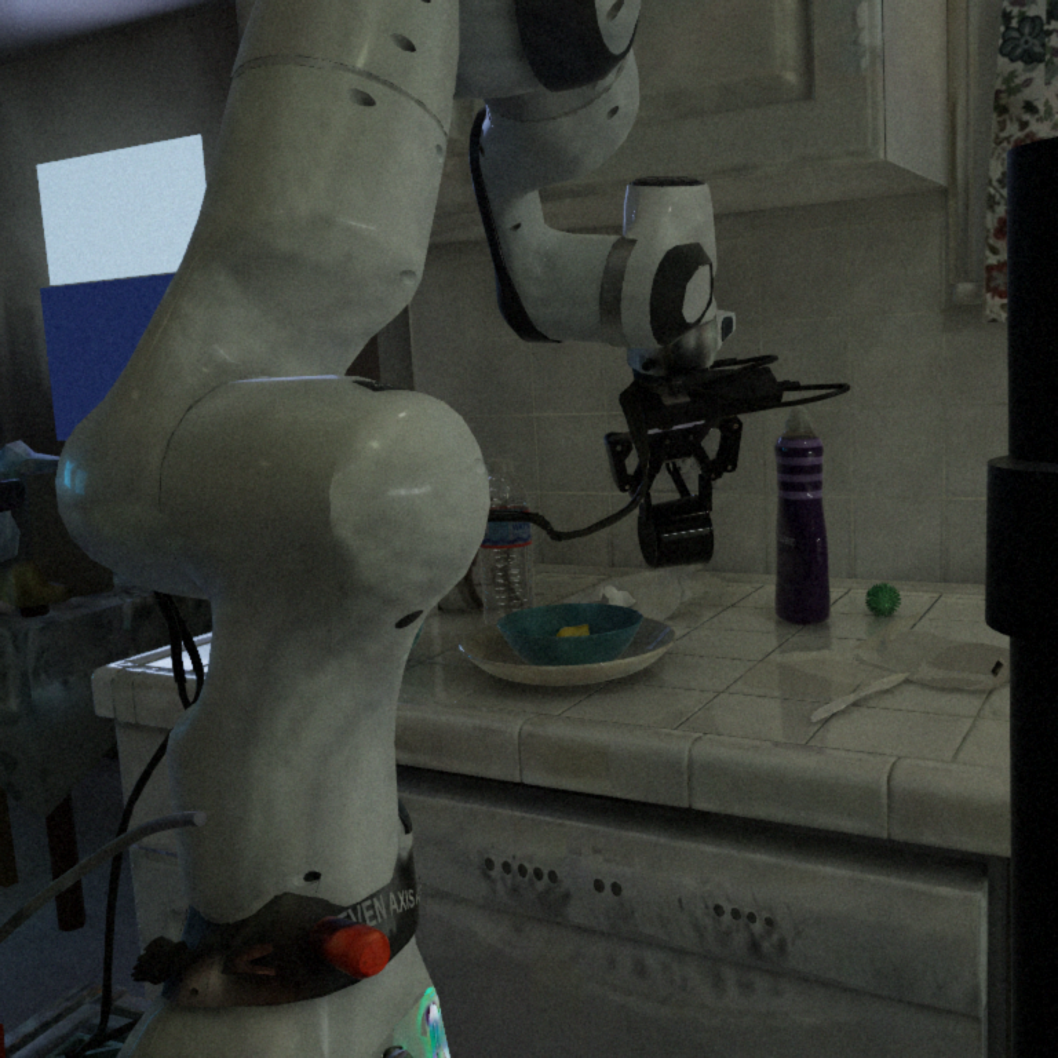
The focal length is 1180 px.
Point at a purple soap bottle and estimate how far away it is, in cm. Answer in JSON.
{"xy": [805, 453], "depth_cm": 127.8}
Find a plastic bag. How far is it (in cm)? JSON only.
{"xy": [981, 660], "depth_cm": 113.3}
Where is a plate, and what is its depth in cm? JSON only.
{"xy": [656, 638], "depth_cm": 120.6}
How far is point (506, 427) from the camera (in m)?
1.707
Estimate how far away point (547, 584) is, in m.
1.617
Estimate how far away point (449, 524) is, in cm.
48.8
